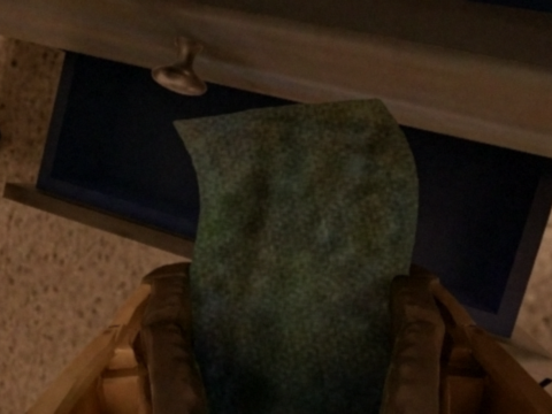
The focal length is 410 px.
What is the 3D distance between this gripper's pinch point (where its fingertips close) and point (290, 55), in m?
0.114

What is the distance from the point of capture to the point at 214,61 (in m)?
0.249

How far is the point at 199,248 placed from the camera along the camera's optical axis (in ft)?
0.427

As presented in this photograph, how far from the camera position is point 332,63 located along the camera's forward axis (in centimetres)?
19.1

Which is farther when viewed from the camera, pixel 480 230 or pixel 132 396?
pixel 480 230

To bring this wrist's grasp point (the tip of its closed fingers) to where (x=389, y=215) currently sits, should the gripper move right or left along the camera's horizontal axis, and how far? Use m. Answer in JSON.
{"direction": "right", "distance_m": 0.030}

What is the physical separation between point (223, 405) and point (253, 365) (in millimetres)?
15

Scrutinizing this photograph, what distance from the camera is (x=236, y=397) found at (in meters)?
0.122

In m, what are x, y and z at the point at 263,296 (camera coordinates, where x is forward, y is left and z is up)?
(0.125, 0.004, -0.027)

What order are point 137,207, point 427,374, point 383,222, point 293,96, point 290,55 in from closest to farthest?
1. point 427,374
2. point 383,222
3. point 290,55
4. point 293,96
5. point 137,207

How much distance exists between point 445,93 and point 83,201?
0.426 meters

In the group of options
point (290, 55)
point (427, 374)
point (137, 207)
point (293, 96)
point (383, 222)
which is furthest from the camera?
point (137, 207)

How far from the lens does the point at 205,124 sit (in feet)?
0.444

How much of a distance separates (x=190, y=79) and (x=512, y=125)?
16.8cm

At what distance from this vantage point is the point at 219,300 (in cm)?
12.7

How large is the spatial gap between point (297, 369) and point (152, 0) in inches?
6.04

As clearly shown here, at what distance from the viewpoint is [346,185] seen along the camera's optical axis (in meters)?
0.126

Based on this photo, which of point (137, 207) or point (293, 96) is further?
point (137, 207)

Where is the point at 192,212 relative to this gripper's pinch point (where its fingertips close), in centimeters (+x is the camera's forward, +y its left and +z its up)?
(37.9, 10.9, 2.1)

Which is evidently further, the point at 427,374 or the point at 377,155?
the point at 377,155

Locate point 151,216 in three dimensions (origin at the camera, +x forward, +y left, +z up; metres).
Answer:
(0.465, 0.140, -0.011)

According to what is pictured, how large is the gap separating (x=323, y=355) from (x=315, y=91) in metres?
0.178

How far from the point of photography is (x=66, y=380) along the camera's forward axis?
0.077 meters

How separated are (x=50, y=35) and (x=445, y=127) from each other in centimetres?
28.9

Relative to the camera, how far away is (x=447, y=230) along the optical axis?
47.9cm

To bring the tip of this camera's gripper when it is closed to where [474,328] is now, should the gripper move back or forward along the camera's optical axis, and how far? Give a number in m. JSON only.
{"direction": "back", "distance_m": 0.046}

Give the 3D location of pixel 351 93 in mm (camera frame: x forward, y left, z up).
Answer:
(238, -44, 66)
